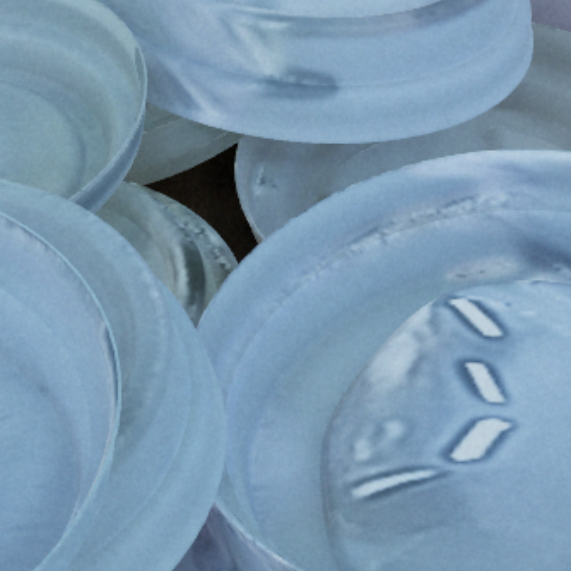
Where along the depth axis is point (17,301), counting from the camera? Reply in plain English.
From the lens, point (17,301) is about 28.7 centimeters away.
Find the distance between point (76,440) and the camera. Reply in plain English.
From the viewpoint of this photo, point (76,440) is 28.0 centimeters away.
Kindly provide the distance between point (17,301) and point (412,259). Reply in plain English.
The 3D distance between point (17,301) and point (412,259) comes to 8.3 centimeters.
